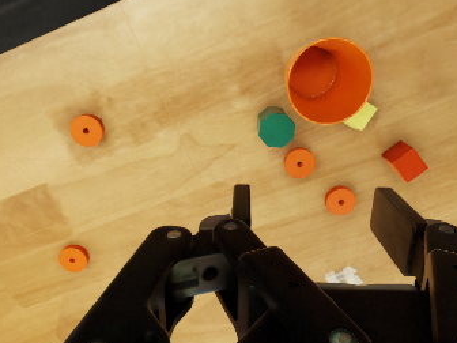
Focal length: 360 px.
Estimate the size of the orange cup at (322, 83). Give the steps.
Physical span ≈ 7.7 cm
Edge pixels: (289, 100), (369, 60)
Apparent span = sqrt((369 - 289)^2 + (100 - 60)^2) = 89 px
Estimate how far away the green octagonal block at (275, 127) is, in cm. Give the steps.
Physical span ≈ 4.4 cm
Edge pixels: (262, 111), (287, 142)
Apparent span = sqrt((287 - 262)^2 + (142 - 111)^2) = 40 px
Distance = focal length * physical span / apparent span = 360 * 4.4 / 40 = 39.6 cm
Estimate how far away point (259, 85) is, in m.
0.404
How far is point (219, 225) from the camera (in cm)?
12.1
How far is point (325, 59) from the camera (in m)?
0.392
